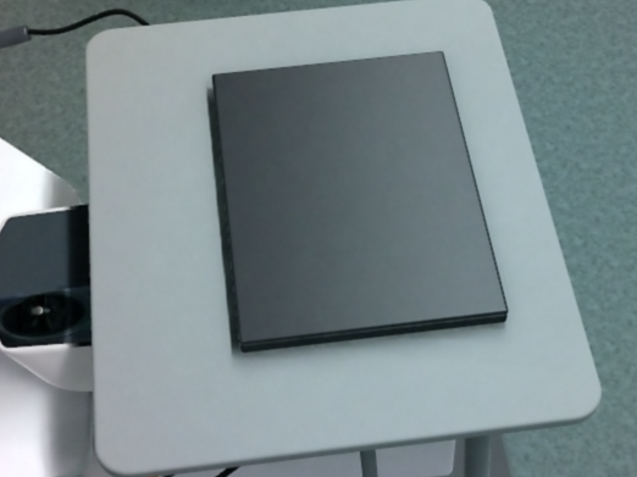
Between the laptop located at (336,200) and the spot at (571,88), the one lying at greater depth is the spot at (571,88).
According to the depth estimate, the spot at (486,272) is 1.18 meters from the camera.
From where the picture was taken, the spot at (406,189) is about 1.24 meters away.
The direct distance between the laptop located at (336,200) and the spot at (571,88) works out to 1.34 meters.
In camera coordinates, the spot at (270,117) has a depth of 1.30 meters.
